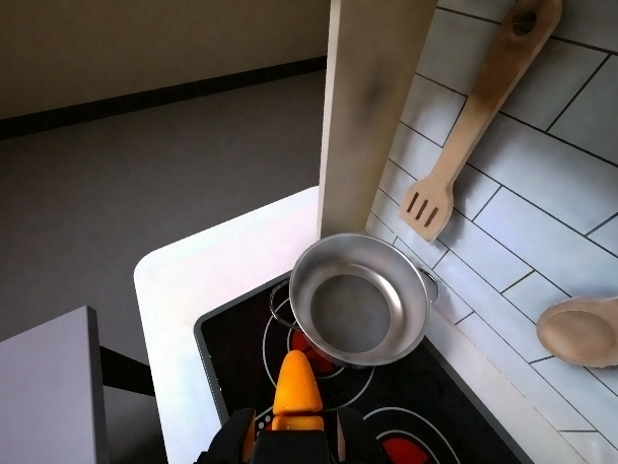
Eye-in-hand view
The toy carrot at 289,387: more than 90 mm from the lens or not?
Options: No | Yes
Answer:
Yes
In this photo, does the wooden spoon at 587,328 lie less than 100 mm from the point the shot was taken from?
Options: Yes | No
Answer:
No
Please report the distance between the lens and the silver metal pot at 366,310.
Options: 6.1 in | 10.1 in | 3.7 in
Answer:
10.1 in
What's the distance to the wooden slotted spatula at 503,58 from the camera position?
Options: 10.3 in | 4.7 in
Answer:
4.7 in
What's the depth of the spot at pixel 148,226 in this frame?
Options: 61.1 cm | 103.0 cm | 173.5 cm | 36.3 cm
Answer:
103.0 cm
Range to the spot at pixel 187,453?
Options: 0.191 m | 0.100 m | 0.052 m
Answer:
0.191 m
